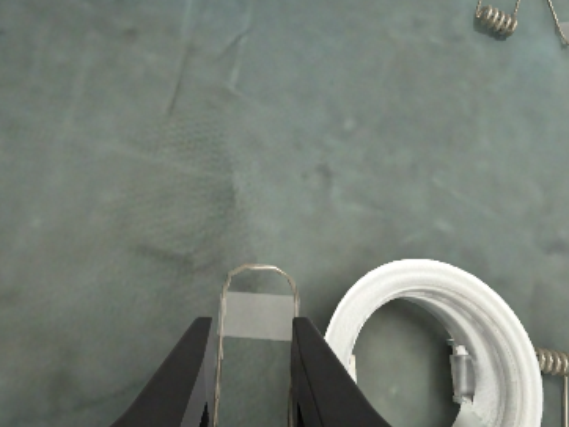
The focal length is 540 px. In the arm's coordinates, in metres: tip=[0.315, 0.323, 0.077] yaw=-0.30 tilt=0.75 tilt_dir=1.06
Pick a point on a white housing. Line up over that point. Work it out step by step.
White housing: pixel (492, 426)
Spot straight below the gripper: (218, 333)
Offset right in the image ~ 0.070 m
Offset up in the image ~ -0.022 m
Image right, in the arm's axes = (cos(yaw), sin(yaw)) = (cos(-0.30), sin(-0.30)) = (0.955, -0.296)
Image up, in the arm's axes = (-sin(yaw), cos(yaw)) = (0.296, 0.955)
Move = offset right * image right + offset up * image up = 0.070 * (0.955, -0.296) + (-0.022) * (0.296, 0.955) = (0.060, -0.042) m
Goal = tip + move = (0.315, 0.323) + (0.060, -0.042) = (0.375, 0.281) m
Length of the move = sqrt(0.060**2 + (-0.042)**2) = 0.073 m
Lined up before moving (within 0.02 m)? 0.073 >= 0.02, so no
